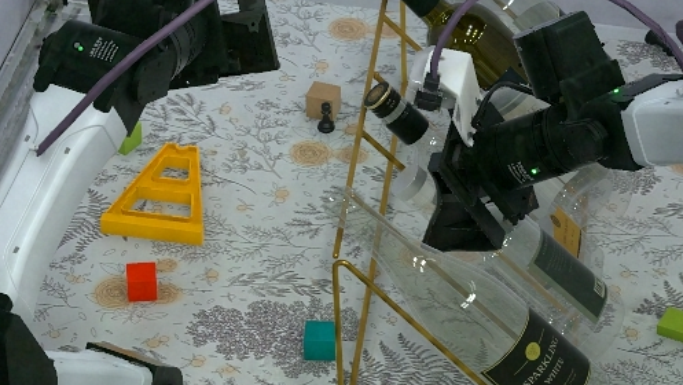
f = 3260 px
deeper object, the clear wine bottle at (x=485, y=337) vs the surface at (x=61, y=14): the surface at (x=61, y=14)
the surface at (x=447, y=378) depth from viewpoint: 2.86 meters
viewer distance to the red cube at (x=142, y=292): 2.94 meters
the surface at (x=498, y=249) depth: 2.73 meters
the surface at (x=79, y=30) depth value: 2.43 meters
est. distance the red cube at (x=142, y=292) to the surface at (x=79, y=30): 0.55 meters
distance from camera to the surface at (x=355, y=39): 3.25 meters
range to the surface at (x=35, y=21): 3.36 meters
